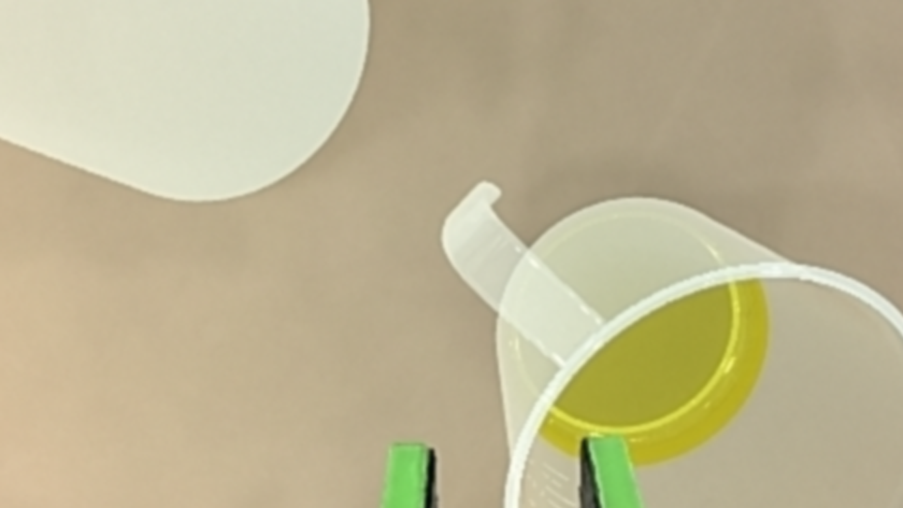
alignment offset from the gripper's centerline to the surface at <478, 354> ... 0.6 cm left, 2.3 cm down.
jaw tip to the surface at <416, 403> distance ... 10.3 cm.
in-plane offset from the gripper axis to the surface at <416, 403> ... 2.7 cm left, 4.0 cm down.
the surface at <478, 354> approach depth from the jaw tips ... 9.4 cm.
